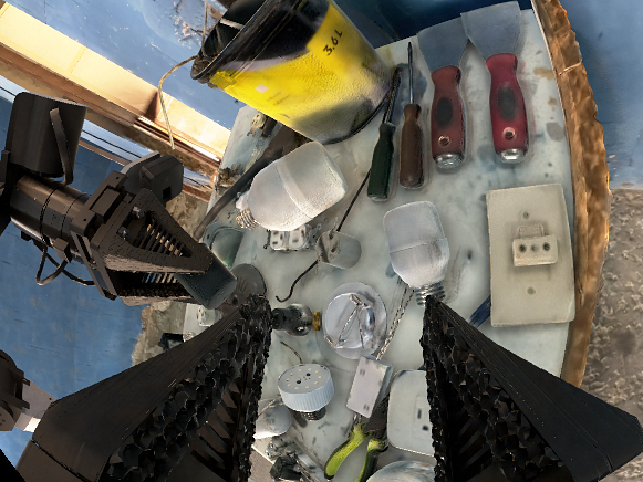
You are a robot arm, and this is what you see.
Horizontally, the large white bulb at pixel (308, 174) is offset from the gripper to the left.
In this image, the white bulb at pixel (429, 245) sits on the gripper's right.
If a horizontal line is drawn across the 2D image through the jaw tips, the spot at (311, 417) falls below it.
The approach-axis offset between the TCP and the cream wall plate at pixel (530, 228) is 10.1 centimetres.
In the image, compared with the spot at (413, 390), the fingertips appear higher.
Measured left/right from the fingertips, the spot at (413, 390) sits 5.1 centimetres to the right.
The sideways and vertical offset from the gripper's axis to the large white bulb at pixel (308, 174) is 4.2 centimetres to the left and 2.0 centimetres down.
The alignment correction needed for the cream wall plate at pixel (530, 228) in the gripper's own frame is 13.9 centimetres to the right and 2.5 centimetres down.
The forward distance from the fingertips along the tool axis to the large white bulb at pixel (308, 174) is 20.2 centimetres.
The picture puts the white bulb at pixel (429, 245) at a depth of 21.3 centimetres.
